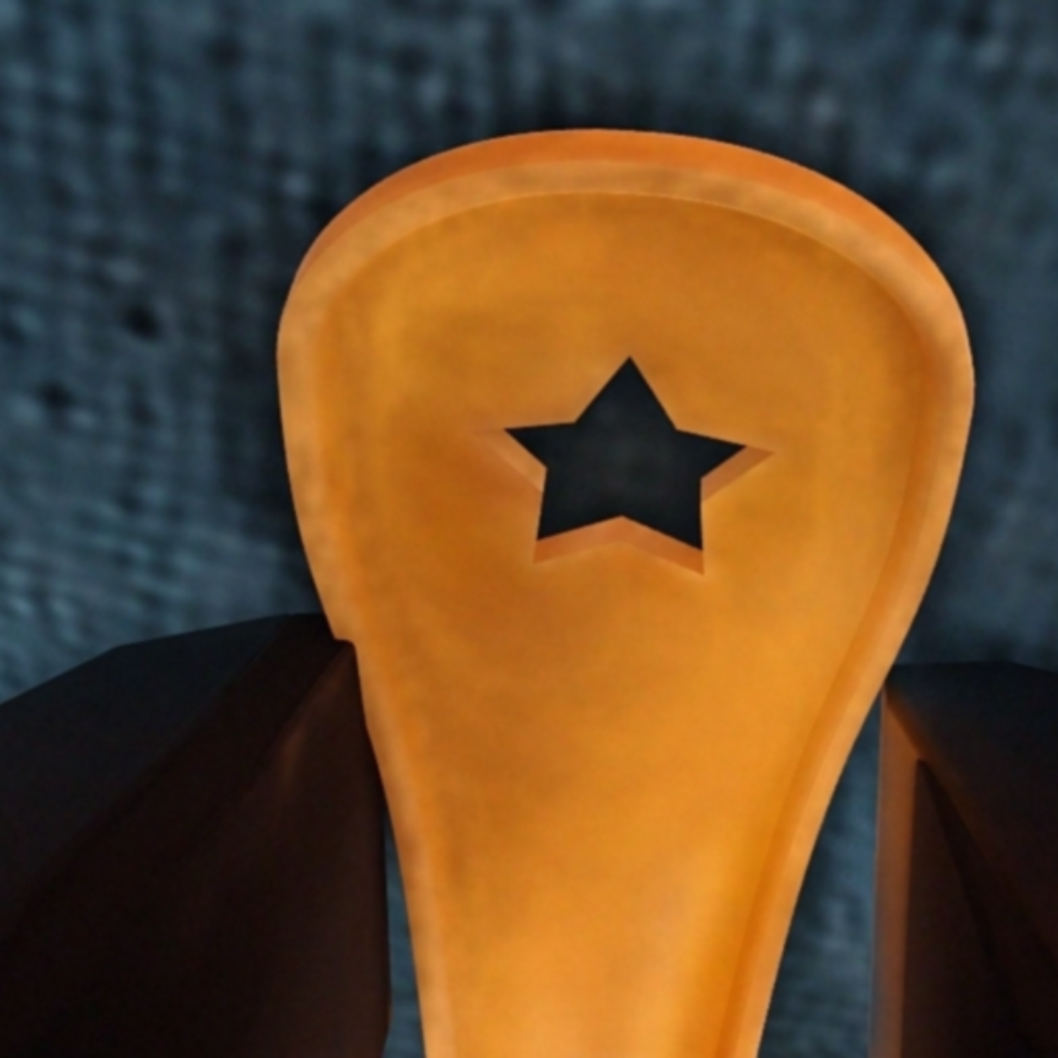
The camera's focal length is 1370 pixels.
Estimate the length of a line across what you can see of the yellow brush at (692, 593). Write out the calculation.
True size ≈ 2.6 cm
Opposite edges: (319, 593), (923, 593)
Size in the image = 923 - 319 = 604 px
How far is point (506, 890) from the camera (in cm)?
7.0
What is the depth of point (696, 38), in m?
0.06
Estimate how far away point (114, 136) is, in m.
0.06
